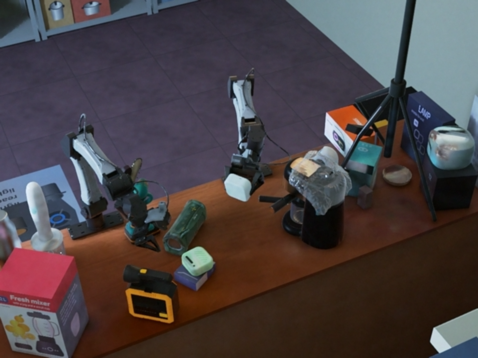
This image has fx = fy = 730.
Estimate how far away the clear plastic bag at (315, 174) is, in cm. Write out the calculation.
True span ≈ 19.2 cm
Edge pixels: (302, 159), (339, 202)
Span in the image = sqrt((339 - 302)^2 + (202 - 159)^2) = 57 px
Distance = focal length * true span / span in the image = 730 * 19.2 / 57 = 245.9 cm
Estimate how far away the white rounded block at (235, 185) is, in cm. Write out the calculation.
True span ≈ 9.2 cm
Edge pixels: (224, 181), (249, 191)
Span in the image = sqrt((249 - 224)^2 + (191 - 181)^2) = 27 px
Distance = focal length * true span / span in the image = 730 * 9.2 / 27 = 248.7 cm
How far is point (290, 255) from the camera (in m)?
2.57
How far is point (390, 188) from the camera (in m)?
2.83
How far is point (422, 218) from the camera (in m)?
2.70
